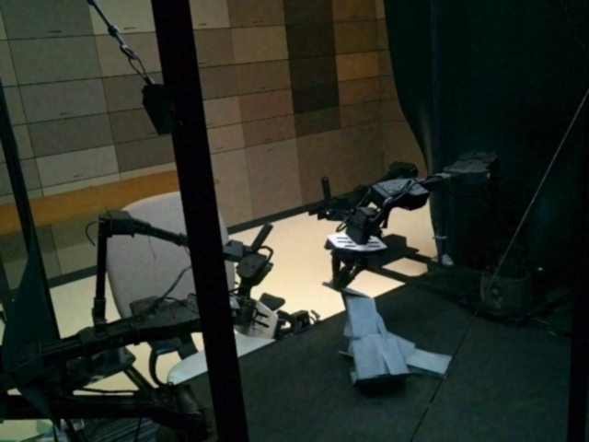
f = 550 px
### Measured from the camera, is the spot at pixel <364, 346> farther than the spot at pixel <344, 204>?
no

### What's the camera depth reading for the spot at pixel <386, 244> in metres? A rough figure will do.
Around 1.9 metres.

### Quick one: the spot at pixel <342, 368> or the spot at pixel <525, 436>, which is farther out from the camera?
The spot at pixel <342, 368> is deeper.

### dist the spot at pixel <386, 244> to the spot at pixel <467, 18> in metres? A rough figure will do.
Straight line: 0.7 metres.

